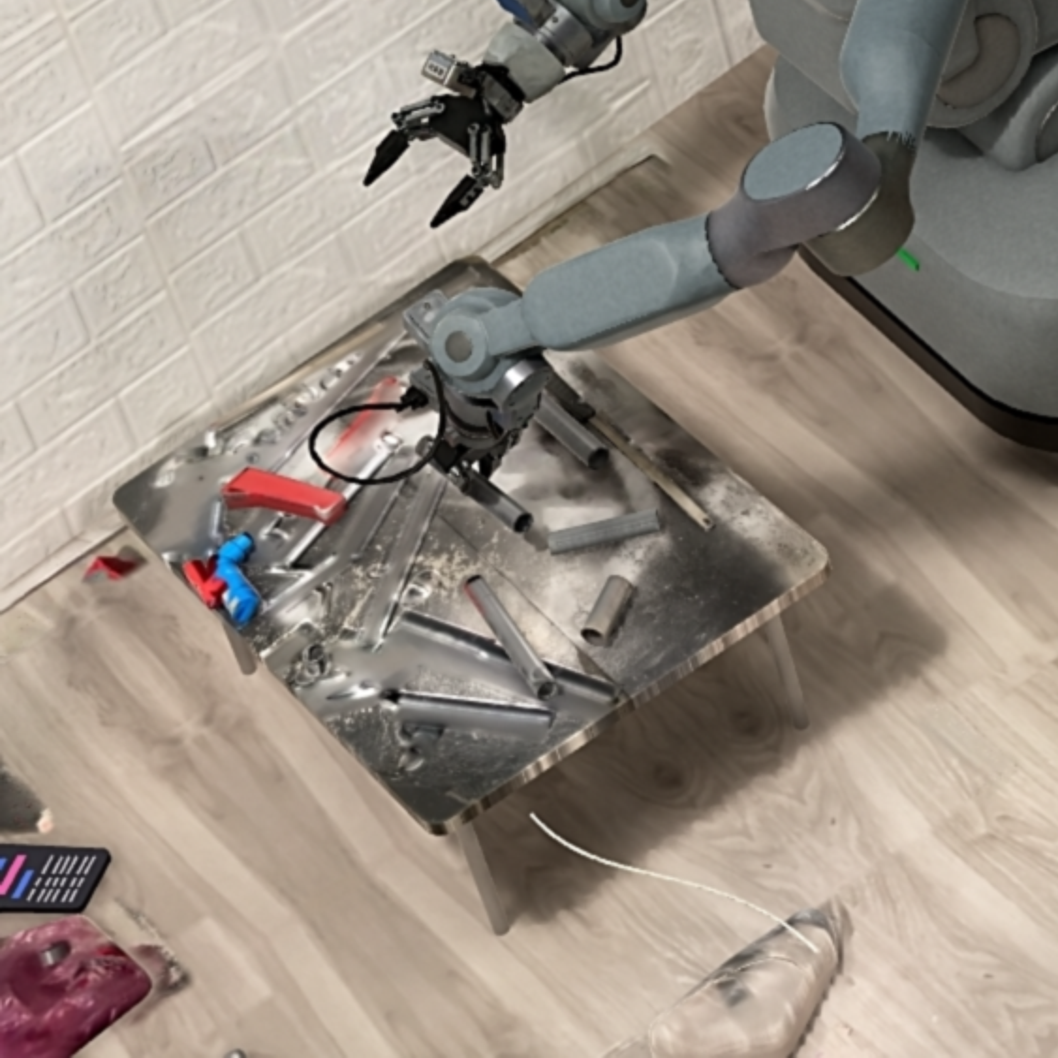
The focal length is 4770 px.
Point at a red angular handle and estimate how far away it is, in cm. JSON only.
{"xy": [267, 489], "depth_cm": 446.8}
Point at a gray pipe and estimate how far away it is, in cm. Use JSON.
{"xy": [504, 510], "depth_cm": 431.2}
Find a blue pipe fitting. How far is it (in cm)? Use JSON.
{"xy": [222, 568], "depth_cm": 439.9}
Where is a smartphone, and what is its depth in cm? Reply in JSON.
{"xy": [34, 878], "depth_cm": 454.3}
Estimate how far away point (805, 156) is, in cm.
387.6
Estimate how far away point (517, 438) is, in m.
4.285
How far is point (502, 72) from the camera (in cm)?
453.3
